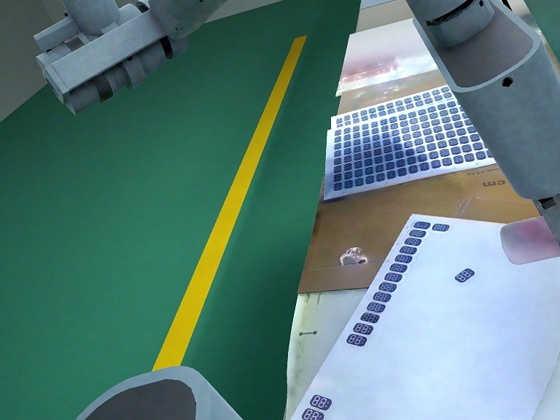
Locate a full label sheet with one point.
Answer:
[426,132]

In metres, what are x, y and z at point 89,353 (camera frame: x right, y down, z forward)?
(-0.616, 0.463, 1.781)

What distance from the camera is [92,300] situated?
201.9 centimetres

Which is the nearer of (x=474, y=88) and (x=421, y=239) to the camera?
(x=474, y=88)

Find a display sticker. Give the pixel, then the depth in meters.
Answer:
(323, 402), 0.448 meters

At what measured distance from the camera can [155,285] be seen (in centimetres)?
197.0

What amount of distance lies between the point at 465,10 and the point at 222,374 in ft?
4.48

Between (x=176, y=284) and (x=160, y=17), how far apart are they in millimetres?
1510

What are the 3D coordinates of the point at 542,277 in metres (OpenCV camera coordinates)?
(0.228, 0.059, 0.480)

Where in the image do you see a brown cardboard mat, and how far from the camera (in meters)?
(353, 227), 0.626 meters

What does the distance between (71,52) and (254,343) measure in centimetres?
119.0

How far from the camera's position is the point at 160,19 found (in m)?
0.52

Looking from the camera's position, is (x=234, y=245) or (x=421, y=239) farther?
(x=234, y=245)

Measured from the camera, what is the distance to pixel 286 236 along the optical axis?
6.428ft

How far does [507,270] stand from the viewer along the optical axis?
0.50m

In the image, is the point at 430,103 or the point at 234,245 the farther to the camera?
the point at 234,245

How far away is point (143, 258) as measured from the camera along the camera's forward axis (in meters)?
2.14

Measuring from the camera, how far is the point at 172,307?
72.36 inches

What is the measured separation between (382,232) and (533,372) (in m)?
0.23

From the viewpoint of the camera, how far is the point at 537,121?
280 mm
